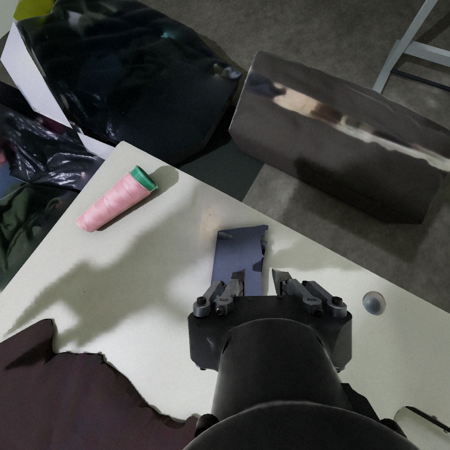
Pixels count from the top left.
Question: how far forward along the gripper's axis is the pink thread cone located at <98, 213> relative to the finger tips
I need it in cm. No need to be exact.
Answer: Looks like 2 cm.

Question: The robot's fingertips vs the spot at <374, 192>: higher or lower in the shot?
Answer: The robot's fingertips are lower in the shot.

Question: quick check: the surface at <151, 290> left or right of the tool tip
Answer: Confirmed: left.

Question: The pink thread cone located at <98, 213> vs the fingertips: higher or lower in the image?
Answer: The pink thread cone located at <98, 213> is higher in the image.

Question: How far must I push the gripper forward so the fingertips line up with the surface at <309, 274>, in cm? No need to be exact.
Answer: I'd say 2 cm.

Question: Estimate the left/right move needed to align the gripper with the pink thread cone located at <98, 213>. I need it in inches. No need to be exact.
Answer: For the pink thread cone located at <98, 213>: 8 in to the left.

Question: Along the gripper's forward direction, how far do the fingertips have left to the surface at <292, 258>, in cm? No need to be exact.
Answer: Something like 3 cm.

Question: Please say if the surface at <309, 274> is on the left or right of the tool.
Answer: Right, that's it.

